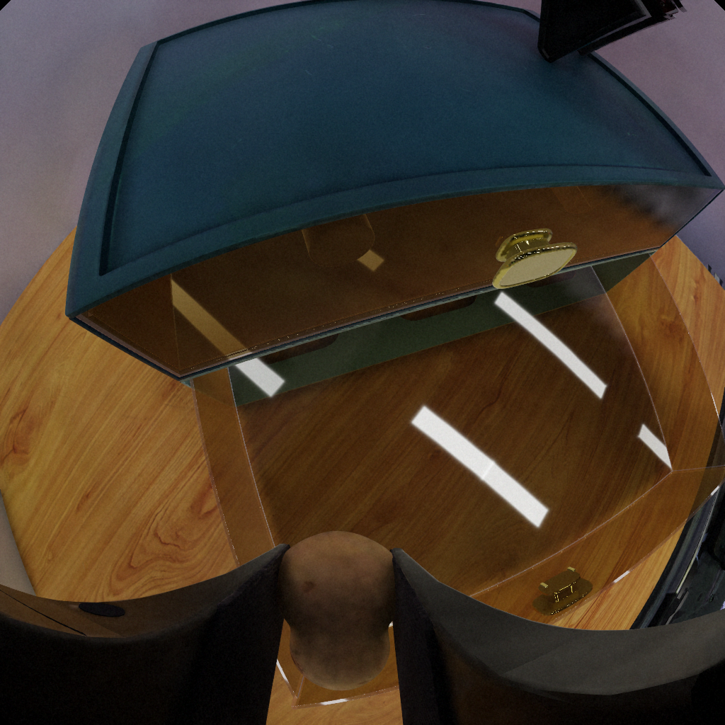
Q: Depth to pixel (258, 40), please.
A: 5.1 inches
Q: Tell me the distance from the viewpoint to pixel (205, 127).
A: 4.0 inches
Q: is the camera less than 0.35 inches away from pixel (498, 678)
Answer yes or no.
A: no
